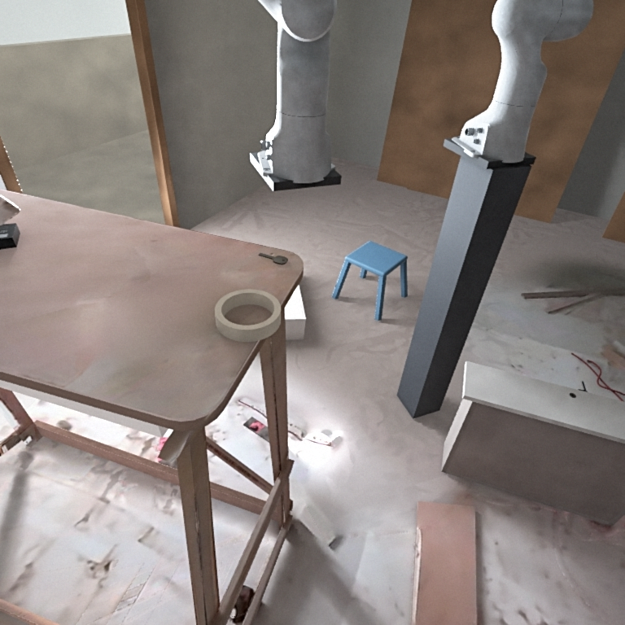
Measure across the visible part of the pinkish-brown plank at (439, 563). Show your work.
Actual size: about 20.4 cm
Opposite edges: (414, 563), (476, 563)
Size in the image = 476 - 414 = 62 px
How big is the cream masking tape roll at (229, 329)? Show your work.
Actual size: about 9.0 cm
Opposite edges: (214, 315), (280, 315)
Size in the image = 280 - 214 = 66 px
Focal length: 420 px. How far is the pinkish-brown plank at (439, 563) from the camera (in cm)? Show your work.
Distance = focal length * actual size / size in the image = 420 * 20.4 / 62 = 138.2 cm
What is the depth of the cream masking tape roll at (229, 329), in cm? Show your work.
Distance = focal length * actual size / size in the image = 420 * 9.0 / 66 = 57.3 cm
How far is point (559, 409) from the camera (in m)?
1.340
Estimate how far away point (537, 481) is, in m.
1.518
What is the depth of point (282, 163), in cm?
97.2
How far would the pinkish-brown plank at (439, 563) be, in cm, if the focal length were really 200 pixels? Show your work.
Distance = focal length * actual size / size in the image = 200 * 20.4 / 62 = 65.8 cm
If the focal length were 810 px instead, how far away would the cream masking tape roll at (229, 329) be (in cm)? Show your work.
Distance = focal length * actual size / size in the image = 810 * 9.0 / 66 = 110.5 cm
